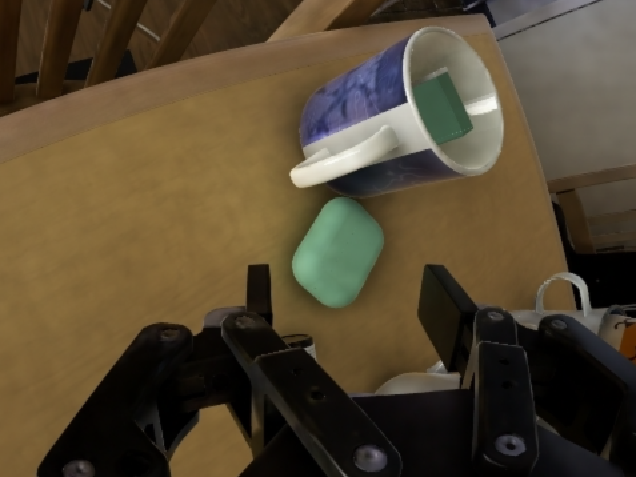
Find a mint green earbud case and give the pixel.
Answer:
[331,239]

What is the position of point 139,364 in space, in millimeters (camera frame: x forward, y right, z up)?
(101, -39, -28)

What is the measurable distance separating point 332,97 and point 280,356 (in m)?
0.187

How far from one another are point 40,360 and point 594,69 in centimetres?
184.8

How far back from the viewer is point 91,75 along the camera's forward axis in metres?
0.378

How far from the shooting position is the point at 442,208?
356 mm

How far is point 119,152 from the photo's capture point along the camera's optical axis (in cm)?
22.2

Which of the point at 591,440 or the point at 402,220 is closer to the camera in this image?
the point at 591,440

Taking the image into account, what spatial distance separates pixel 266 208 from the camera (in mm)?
268

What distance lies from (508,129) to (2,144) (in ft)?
1.322

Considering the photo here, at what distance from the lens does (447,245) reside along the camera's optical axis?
35.6 cm

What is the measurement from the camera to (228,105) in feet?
0.855

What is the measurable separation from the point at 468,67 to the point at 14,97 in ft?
1.201

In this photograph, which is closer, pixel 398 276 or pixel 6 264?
pixel 6 264

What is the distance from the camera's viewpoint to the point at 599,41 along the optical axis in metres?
1.447

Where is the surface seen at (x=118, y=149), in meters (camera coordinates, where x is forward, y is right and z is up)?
(0.222, -0.096, 0.044)

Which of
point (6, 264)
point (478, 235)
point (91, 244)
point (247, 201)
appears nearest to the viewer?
point (6, 264)

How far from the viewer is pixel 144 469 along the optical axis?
0.249ft
